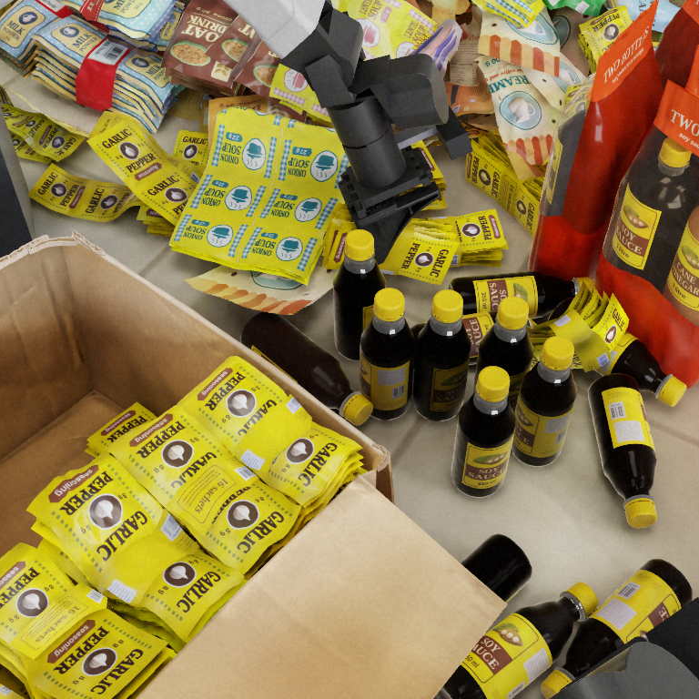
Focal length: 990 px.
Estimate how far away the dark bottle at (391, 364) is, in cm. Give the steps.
Real size ~ 5.8 cm
Edges: (359, 364), (413, 364)
Size in pixels = 413 - 359 = 54 px
Distance = focal length * real size / size in pixels = 990 * 5.8 / 54 = 106.3 cm
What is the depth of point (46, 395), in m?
1.034
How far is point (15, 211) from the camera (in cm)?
115.3
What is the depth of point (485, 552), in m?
0.951
